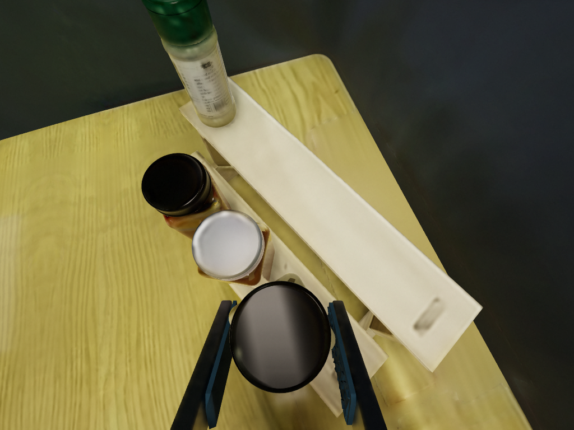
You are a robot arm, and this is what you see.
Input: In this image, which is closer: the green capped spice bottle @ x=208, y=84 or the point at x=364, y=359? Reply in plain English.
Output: In the comparison between the green capped spice bottle @ x=208, y=84 and the point at x=364, y=359, the closer to the camera is the green capped spice bottle @ x=208, y=84.
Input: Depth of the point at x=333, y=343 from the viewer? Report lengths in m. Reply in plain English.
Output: In this image, the depth of the point at x=333, y=343 is roughly 0.119 m.
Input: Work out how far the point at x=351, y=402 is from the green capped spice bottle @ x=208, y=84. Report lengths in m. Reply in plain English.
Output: Measured in 3D, the distance from the point at x=351, y=402 to the green capped spice bottle @ x=208, y=84 is 0.203 m.
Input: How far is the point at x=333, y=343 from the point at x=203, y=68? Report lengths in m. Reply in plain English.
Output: As the crow flies, the point at x=333, y=343 to the point at x=203, y=68 is 0.185 m.
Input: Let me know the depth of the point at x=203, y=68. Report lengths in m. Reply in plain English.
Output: The scene depth at the point at x=203, y=68 is 0.165 m.
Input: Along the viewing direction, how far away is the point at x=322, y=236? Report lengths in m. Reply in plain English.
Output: Along the camera's viewing axis, the point at x=322, y=236 is 0.189 m out.
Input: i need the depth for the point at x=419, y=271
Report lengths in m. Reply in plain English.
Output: Relative to the camera, the point at x=419, y=271 sits at a depth of 0.181 m.
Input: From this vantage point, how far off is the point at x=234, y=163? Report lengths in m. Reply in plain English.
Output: Along the camera's viewing axis, the point at x=234, y=163 is 0.210 m out.
